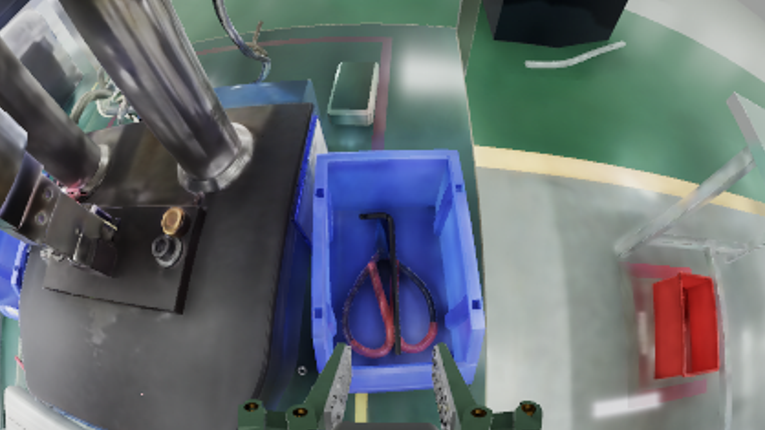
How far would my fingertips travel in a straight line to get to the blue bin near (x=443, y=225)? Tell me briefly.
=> 143 millimeters in a straight line.
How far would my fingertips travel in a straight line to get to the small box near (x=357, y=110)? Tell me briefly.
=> 269 millimeters in a straight line.
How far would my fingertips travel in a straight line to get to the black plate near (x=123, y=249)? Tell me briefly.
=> 232 millimeters in a straight line.
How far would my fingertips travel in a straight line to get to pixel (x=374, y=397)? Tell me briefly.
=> 102 millimeters in a straight line.
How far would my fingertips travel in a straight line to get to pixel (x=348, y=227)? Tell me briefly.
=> 163 millimeters in a straight line.
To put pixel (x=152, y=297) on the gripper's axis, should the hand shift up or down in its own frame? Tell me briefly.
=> Move the gripper up.
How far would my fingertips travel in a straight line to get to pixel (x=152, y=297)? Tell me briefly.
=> 180 millimeters in a straight line.
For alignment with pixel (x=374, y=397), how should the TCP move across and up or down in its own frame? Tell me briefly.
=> Shift 16 millimeters left and 72 millimeters down.
